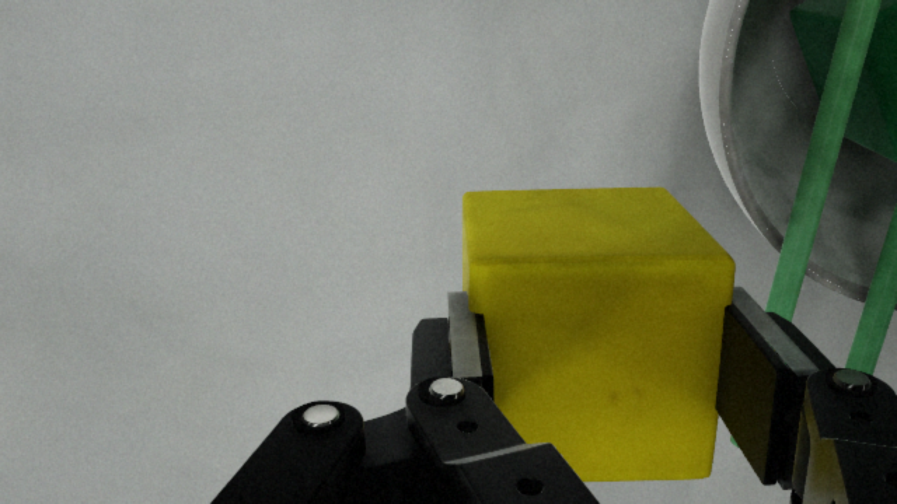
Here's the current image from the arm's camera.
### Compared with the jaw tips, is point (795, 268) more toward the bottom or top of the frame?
top

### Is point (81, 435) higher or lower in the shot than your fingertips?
lower

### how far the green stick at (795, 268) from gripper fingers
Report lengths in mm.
94 mm

